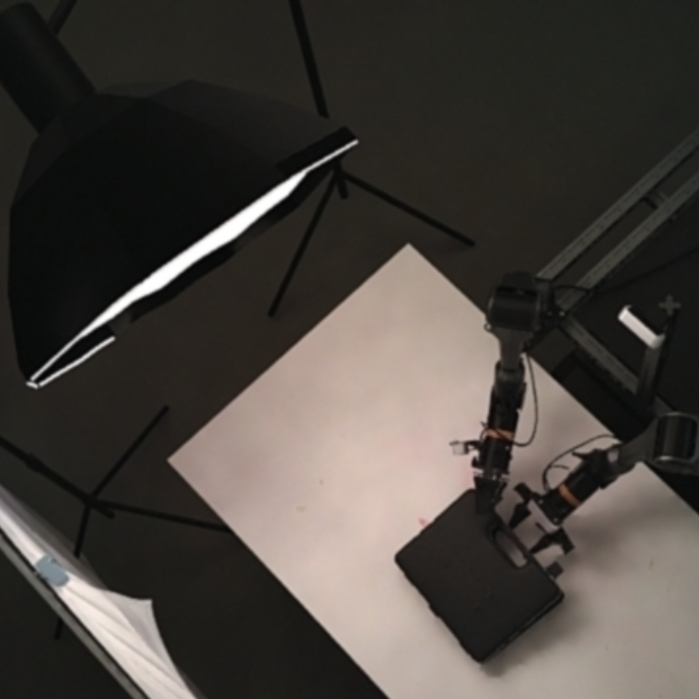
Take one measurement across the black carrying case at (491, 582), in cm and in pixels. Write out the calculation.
Actual span ≈ 27.8 cm
Edges: (436, 517), (529, 628)
Span in pixels = √((529 - 436)² + (628 - 517)²) = 145 px
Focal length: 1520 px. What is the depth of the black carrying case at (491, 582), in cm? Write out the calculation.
Distance from the camera = focal length × actual span / span in pixels = 1520 × 27.8 / 145 = 291.4 cm
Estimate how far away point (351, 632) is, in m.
2.978
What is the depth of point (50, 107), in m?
2.201
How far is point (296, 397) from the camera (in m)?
3.156
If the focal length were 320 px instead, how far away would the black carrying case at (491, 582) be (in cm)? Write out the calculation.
Distance from the camera = focal length × actual span / span in pixels = 320 × 27.8 / 145 = 61.4 cm
